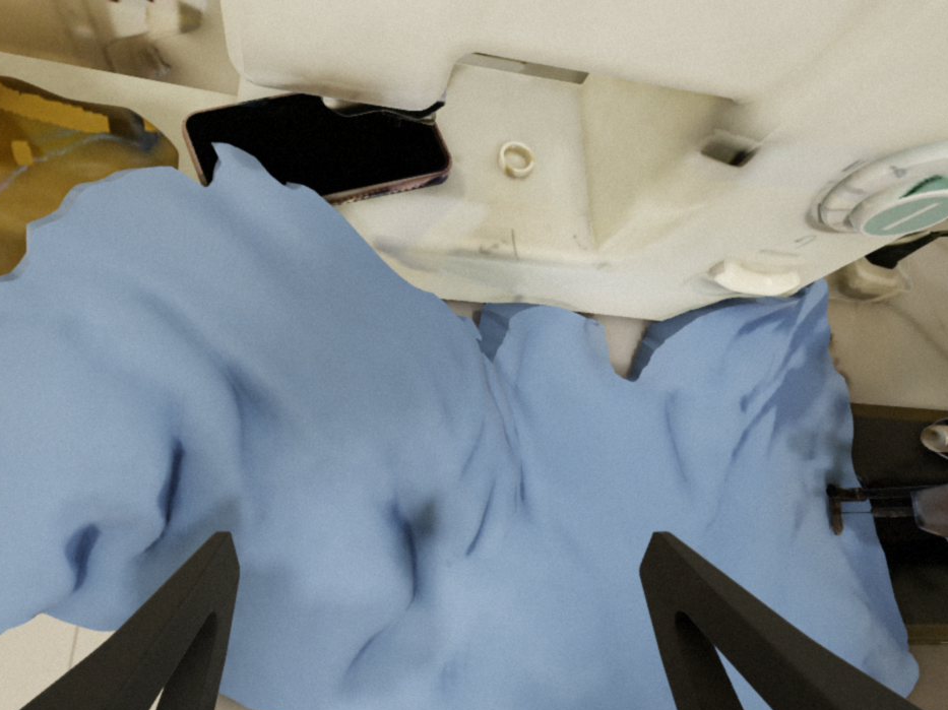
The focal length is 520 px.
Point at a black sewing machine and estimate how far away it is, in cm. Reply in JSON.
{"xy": [905, 464], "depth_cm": 42.0}
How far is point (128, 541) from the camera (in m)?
0.243
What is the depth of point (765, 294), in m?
0.333
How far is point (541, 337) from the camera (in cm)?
36.6
